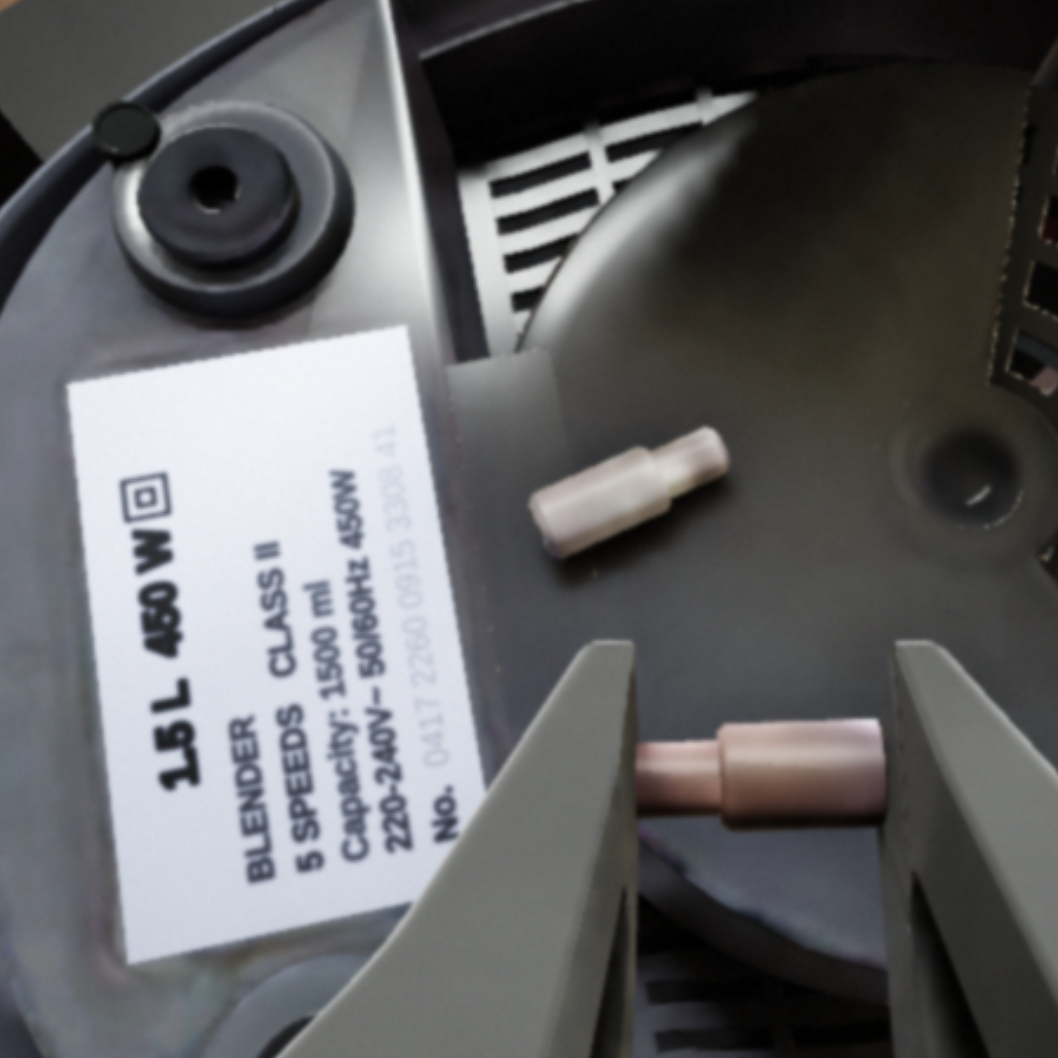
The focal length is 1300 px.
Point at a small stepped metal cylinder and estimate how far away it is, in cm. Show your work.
Position in the image: (809, 788)
Edge pixels: (636, 781), (888, 773)
Span in pixels = sqrt((888 - 636)**2 + (781 - 773)**2) = 252 px
True span ~ 1.6 cm
Distance from the camera = focal length * true span / span in pixels = 1300 * 1.6 / 252 = 8.3 cm
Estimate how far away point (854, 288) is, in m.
0.134
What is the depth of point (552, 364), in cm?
13.2
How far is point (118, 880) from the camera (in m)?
0.118
